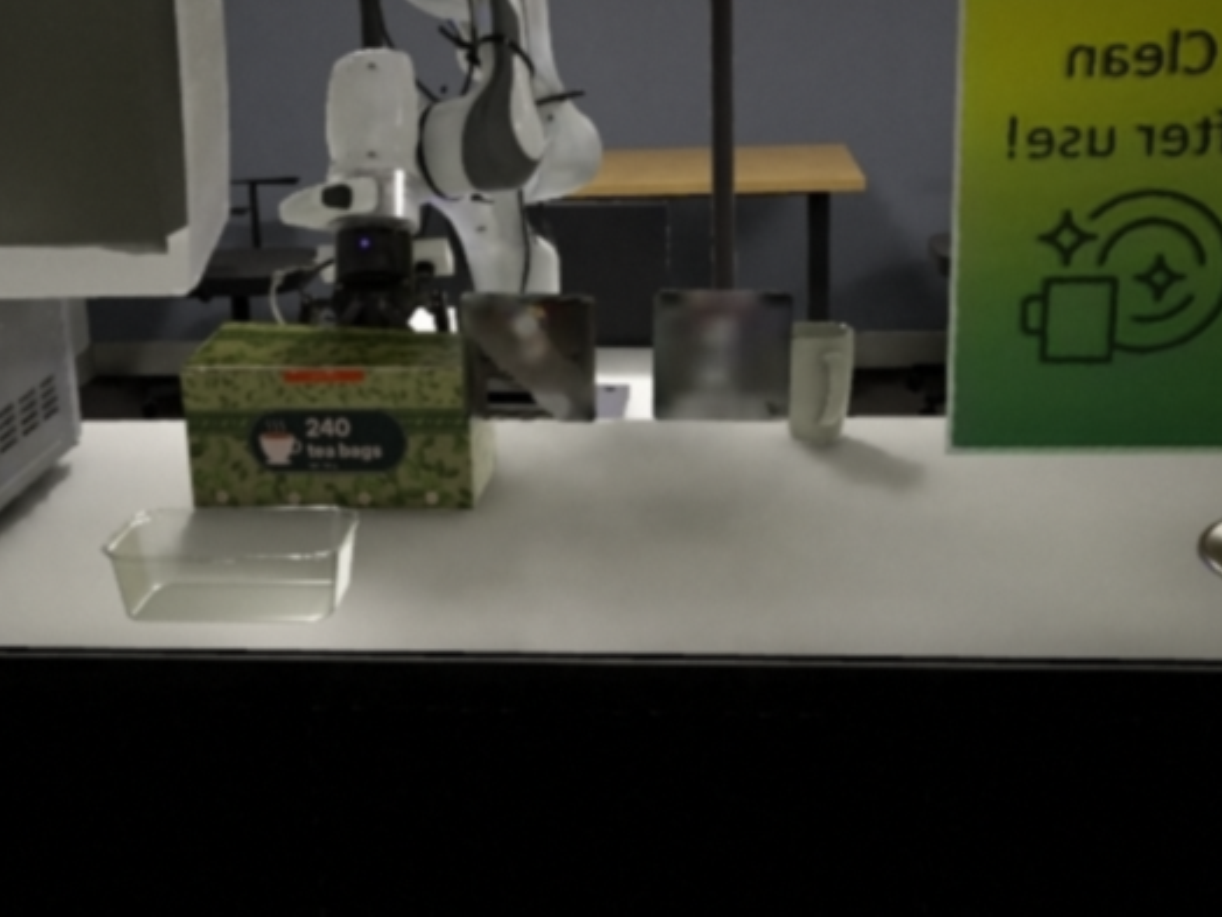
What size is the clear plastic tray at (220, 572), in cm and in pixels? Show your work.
Physical size ~ 16.8 cm
Edge pixels: (112, 564), (349, 564)
Size in the image = 349 - 112 = 237 px
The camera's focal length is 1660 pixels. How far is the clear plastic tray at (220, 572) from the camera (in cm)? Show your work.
Distance = focal length * physical size / size in the image = 1660 * 16.8 / 237 = 117.7 cm
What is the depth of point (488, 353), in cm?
106.7
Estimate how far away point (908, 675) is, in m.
1.082
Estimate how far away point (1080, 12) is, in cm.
97.6
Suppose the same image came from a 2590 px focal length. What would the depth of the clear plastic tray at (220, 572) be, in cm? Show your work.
Distance = focal length * physical size / size in the image = 2590 * 16.8 / 237 = 183.6 cm
